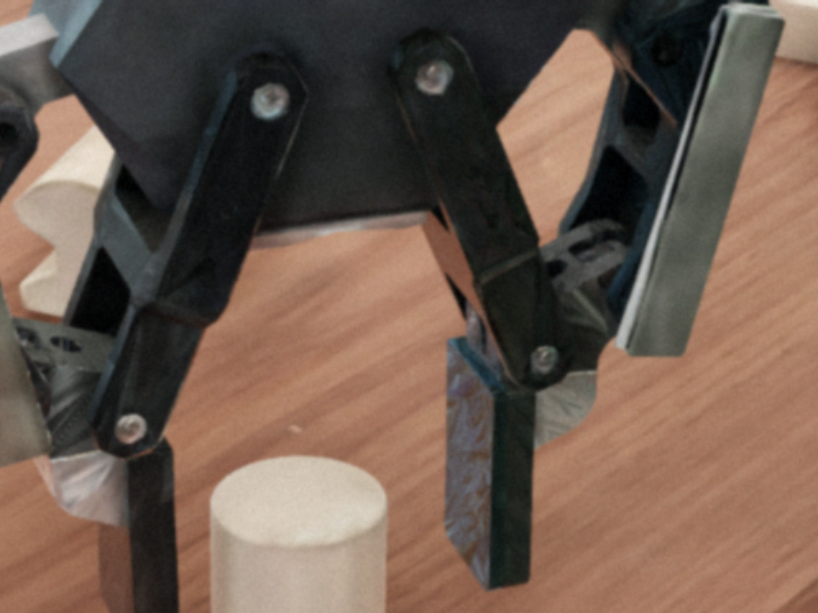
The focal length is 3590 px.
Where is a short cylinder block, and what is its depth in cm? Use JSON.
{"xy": [286, 554], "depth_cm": 57.1}
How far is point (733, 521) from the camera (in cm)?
63.5
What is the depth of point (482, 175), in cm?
53.9
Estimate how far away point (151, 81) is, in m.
0.521
